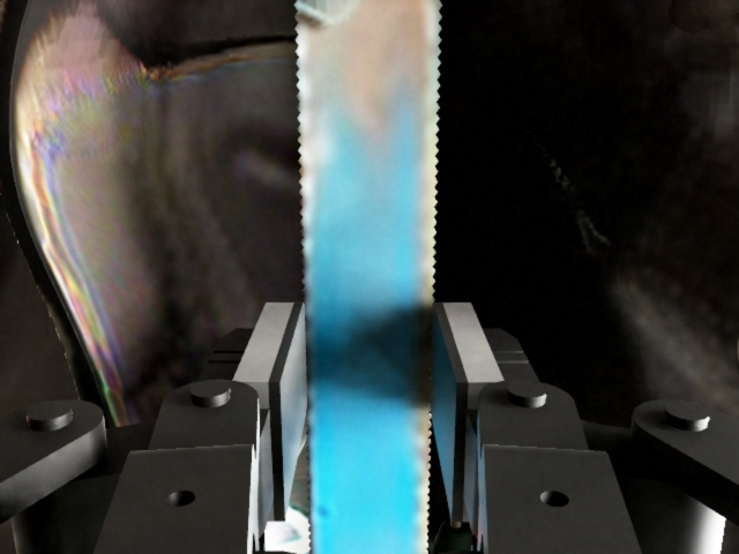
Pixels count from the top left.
[request] Next, the distance between the point at x=686, y=261 and the point at x=180, y=357. [centimetres] Roughly is fine.
[reply] 10 centimeters
[request] How far does the camera sit from the point at x=300, y=356? [centimetres] Roughly is fine.
[reply] 13 centimeters
[request] Is the point at x=612, y=136 farther from the camera than the point at x=231, y=374?
[reply] yes
